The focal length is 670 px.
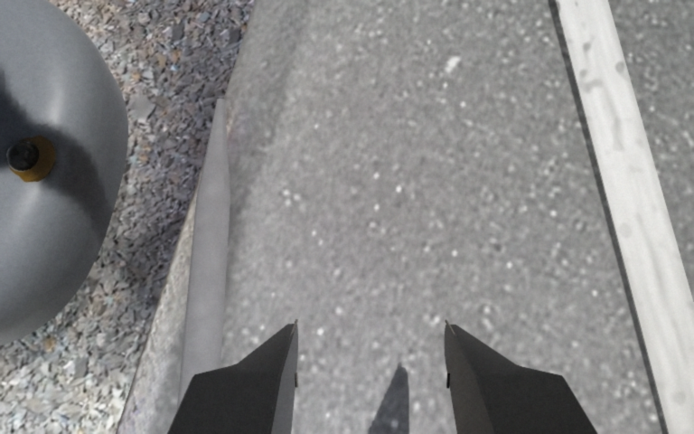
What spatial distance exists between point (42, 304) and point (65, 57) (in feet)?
1.16

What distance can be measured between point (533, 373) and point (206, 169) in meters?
0.09

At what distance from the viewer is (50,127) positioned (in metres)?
0.91

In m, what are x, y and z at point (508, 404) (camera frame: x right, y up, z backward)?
(0.021, -0.024, -0.086)

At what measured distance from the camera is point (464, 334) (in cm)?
11.8

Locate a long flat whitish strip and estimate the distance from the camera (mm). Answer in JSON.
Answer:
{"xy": [613, 82], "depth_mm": 166}

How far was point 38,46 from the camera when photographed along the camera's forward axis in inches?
36.83

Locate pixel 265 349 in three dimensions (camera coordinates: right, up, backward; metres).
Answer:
(-0.013, -0.021, -0.107)

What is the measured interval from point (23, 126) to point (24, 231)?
0.473ft

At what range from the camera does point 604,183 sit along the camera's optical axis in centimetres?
16.0

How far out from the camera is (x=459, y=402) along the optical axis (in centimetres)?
10.8

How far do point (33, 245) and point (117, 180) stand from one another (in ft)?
0.69

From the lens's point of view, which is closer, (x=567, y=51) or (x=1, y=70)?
(x=567, y=51)

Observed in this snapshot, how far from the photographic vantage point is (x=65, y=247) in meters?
0.94

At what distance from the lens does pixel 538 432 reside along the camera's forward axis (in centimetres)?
8.0

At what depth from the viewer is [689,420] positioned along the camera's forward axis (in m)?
0.15

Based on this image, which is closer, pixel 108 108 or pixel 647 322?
pixel 647 322

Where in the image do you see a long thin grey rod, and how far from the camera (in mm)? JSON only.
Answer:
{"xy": [211, 192], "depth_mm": 154}
